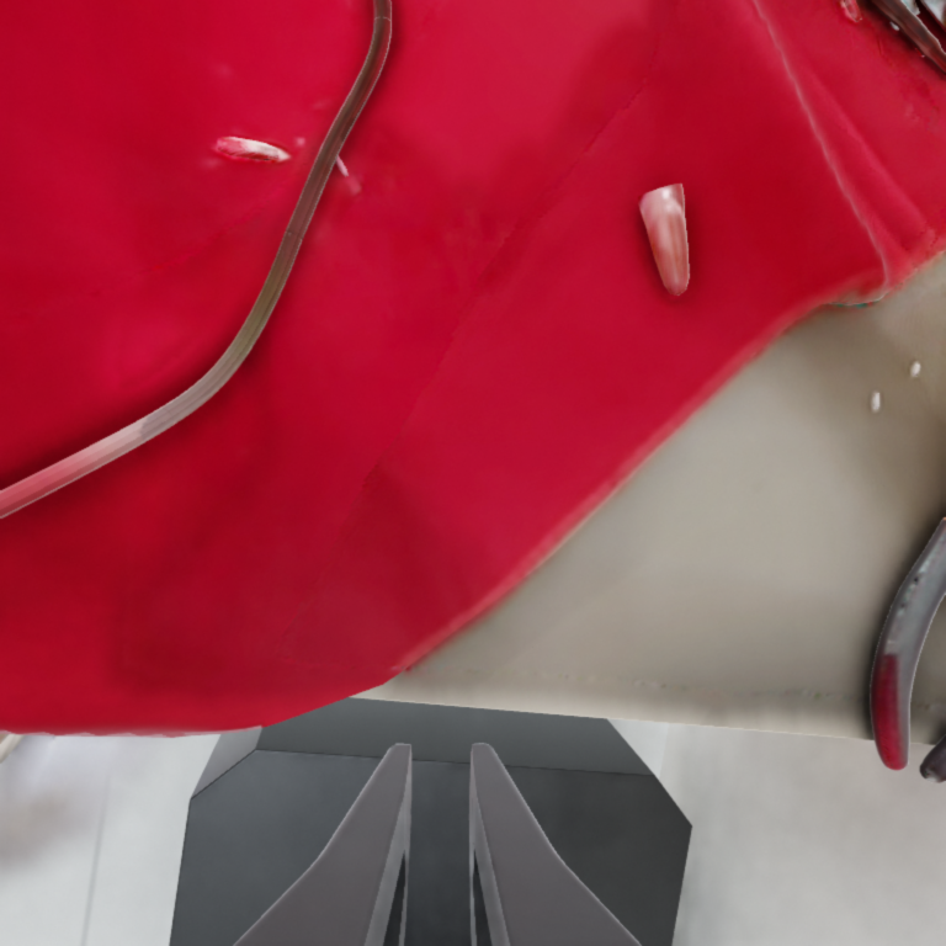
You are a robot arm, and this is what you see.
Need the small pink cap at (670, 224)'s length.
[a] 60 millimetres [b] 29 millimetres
b
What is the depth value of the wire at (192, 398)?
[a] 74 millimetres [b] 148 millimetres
b
